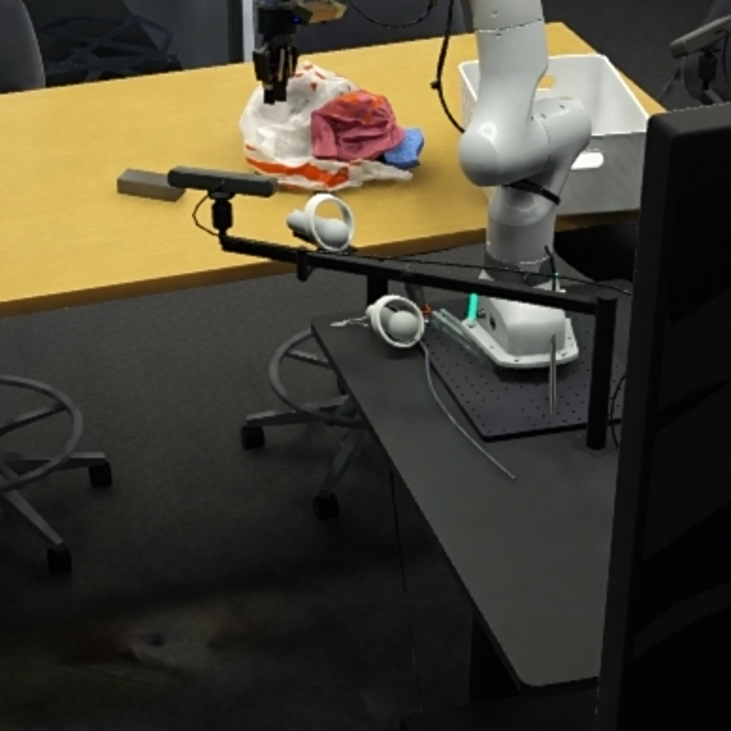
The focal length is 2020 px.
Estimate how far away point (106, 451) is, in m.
4.898
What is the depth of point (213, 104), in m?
4.131
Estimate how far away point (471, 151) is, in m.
3.182
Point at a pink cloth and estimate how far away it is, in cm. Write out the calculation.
Location: (340, 119)
Edge pixels: (310, 132), (395, 120)
Apparent size = √((395 - 310)² + (132 - 120)²) = 86 px
Physical size ≈ 16.6 cm
Depth = focal length · physical size / apparent size = 2020 · 16.6 / 86 = 389.9 cm
